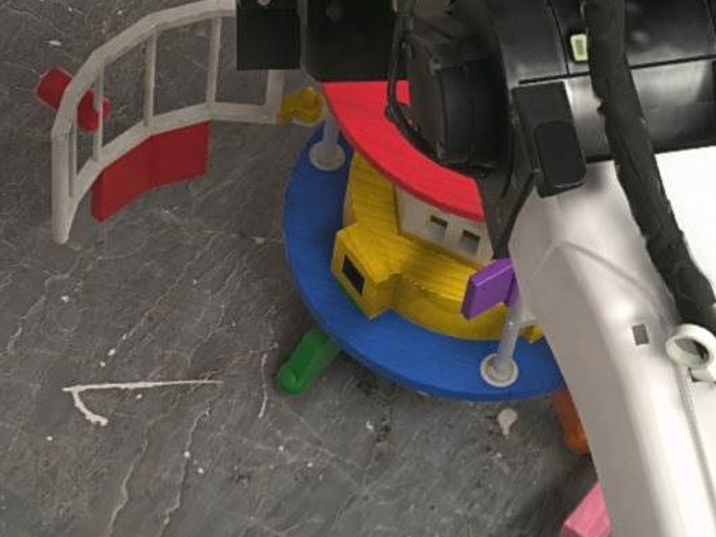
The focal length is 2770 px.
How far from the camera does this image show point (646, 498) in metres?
0.678

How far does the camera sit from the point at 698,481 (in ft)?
2.207

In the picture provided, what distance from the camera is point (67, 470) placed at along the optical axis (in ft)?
3.954

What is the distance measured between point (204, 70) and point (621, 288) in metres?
0.656

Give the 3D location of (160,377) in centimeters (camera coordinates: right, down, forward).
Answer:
(-8.8, 4.9, 123.3)

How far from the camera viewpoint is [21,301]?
1247 mm

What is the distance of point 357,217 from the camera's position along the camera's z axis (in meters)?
1.184

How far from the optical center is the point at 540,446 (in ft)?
4.050

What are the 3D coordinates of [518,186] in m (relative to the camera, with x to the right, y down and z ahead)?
(0.041, -0.021, 0.713)

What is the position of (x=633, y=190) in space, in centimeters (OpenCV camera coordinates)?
(6.7, -1.9, 67.9)

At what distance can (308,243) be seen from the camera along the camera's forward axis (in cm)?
121.0

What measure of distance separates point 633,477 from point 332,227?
0.541 metres

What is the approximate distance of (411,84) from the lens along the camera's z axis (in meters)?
0.745

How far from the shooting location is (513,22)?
0.712 metres

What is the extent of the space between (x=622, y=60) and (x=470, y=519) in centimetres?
56.1

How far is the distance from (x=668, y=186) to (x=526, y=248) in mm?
42
